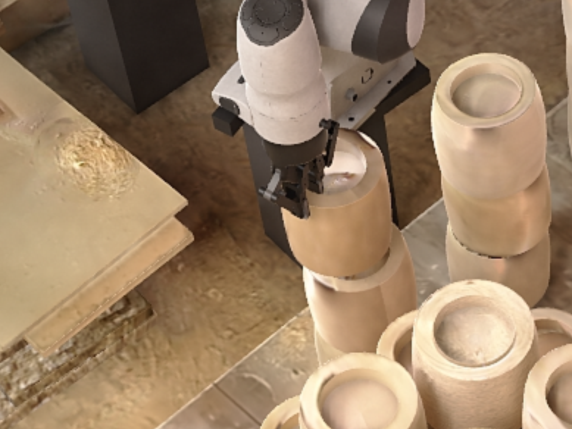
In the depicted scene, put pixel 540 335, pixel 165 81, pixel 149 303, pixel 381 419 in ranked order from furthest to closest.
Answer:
pixel 165 81
pixel 149 303
pixel 540 335
pixel 381 419

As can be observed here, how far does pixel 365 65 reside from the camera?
10.095 feet

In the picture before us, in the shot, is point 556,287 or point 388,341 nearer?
point 388,341

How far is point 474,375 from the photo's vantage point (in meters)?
2.453

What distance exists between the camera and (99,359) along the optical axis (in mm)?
3286

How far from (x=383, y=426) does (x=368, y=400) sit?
1.44 inches

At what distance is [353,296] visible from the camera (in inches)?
112.44

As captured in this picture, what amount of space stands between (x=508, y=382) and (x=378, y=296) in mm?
424

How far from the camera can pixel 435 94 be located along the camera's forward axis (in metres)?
2.858

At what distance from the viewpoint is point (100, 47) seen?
139.23 inches

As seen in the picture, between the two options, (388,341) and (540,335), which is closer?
(388,341)

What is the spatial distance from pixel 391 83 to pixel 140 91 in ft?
1.848

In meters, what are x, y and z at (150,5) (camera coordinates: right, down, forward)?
(-0.199, -0.308, 3.445)

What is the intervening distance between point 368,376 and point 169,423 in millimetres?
665

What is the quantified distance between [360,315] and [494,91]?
1.050 ft

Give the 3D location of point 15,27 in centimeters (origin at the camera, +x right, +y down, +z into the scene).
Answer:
(-42.3, -29.3, 367.0)

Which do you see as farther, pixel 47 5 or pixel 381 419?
pixel 47 5

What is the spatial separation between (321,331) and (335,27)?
0.558 meters

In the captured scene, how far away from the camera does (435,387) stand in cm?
248.3

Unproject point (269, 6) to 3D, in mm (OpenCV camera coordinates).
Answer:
(-17, -219, 2469)

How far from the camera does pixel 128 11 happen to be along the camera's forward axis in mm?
3421

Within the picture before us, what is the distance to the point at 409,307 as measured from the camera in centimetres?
292.6

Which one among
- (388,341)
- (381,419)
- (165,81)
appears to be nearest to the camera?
(381,419)
